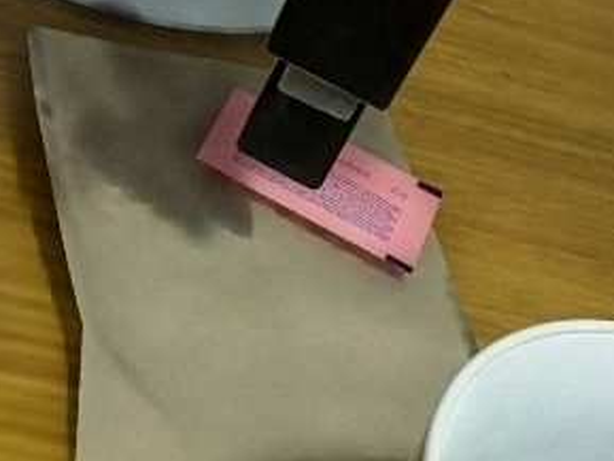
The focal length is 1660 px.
The range from the camera to point (15,349) is 14.1 in.
The scene depth at point (570,445) is 12.2 in.
The z-distance from the camera to point (145,289) is 14.8 in.
The camera is separated from point (158,209) by 15.4 in.
Relative to the camera, point (351,205) sits at a depth of 16.5 in.
In this image, the depth of point (32,398) is roughly 13.8 in.
Point (544,90) lies at roughly 19.5 in from the camera.
In the real scene, point (570,445) and point (145,289) are separated by 4.4 in, point to point.
